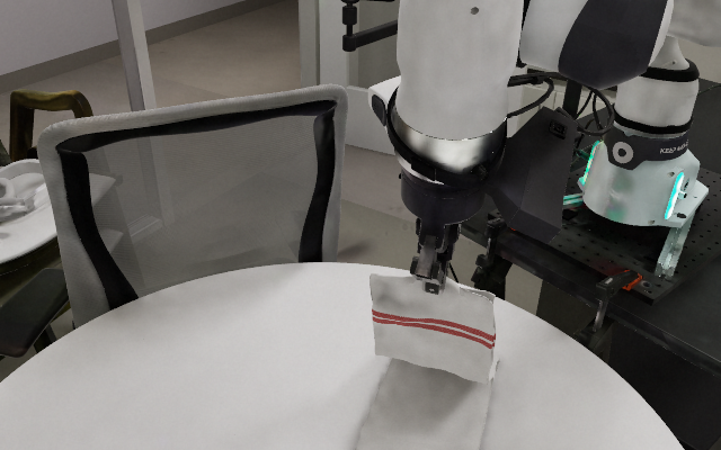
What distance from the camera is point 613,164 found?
106.0cm

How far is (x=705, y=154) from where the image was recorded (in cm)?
141.3

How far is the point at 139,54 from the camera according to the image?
7.491 feet

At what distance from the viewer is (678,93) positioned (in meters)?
0.974

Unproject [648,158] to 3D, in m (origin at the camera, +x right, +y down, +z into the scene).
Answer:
(0.427, -0.099, 1.020)

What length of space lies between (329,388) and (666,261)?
538mm

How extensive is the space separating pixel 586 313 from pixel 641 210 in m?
0.192

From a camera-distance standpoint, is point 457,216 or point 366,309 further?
point 366,309

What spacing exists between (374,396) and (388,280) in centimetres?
24.8

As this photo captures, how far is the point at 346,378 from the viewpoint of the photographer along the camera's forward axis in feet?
3.061

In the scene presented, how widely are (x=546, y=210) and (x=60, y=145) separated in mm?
628

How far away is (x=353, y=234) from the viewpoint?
2616mm

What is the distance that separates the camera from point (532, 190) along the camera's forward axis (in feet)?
1.744

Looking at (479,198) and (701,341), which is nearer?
(479,198)

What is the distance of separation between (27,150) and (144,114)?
116.3 cm

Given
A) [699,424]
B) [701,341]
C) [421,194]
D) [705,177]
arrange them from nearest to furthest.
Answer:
[421,194]
[701,341]
[705,177]
[699,424]

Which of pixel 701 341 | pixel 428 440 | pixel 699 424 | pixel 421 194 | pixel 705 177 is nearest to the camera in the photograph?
pixel 421 194

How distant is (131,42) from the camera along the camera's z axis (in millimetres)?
2259

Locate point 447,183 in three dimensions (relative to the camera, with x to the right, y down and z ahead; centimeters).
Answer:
(6.8, -3.2, 53.2)

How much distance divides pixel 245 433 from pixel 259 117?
1.337ft

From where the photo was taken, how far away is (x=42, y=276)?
1.315 meters

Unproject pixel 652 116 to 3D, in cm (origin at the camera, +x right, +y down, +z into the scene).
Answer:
(42.3, -15.7, 99.5)

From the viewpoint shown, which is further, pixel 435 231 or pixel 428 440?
pixel 428 440
